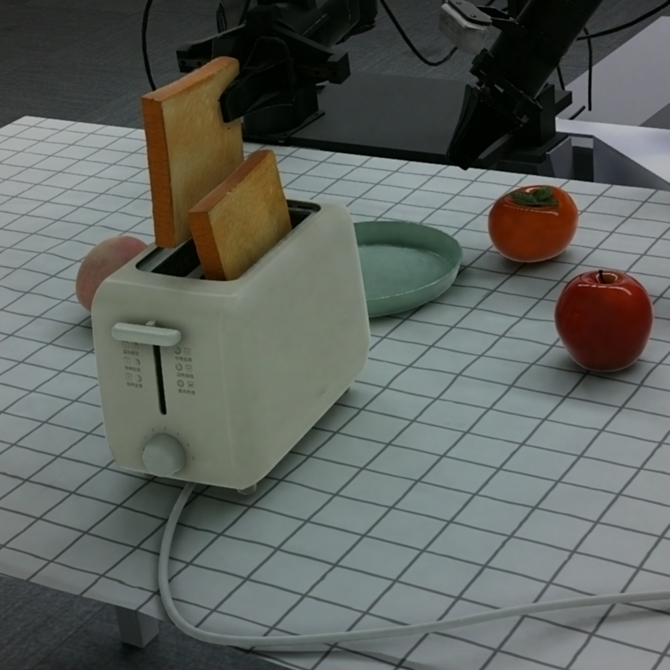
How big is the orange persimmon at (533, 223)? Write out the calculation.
Physical size ≈ 8.3 cm
Endpoints: (487, 223), (577, 223)
Size in the image = 577 − 487 = 90 px
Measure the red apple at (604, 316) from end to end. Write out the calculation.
Physical size ≈ 8.2 cm
Endpoints: (604, 270), (604, 371)
Size in the image = 371 − 270 = 101 px
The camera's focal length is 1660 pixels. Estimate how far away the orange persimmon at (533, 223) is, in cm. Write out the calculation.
Depth = focal length × physical size ÷ size in the image = 1660 × 8.3 ÷ 90 = 153.1 cm
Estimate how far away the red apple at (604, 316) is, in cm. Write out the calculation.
Depth = focal length × physical size ÷ size in the image = 1660 × 8.2 ÷ 101 = 134.8 cm
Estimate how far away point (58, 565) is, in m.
1.175
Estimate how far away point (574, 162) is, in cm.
189.3
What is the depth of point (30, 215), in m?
1.791
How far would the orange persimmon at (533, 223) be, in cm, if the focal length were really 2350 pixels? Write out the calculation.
Depth = focal length × physical size ÷ size in the image = 2350 × 8.3 ÷ 90 = 216.7 cm
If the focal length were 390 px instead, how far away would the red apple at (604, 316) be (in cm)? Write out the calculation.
Depth = focal length × physical size ÷ size in the image = 390 × 8.2 ÷ 101 = 31.7 cm
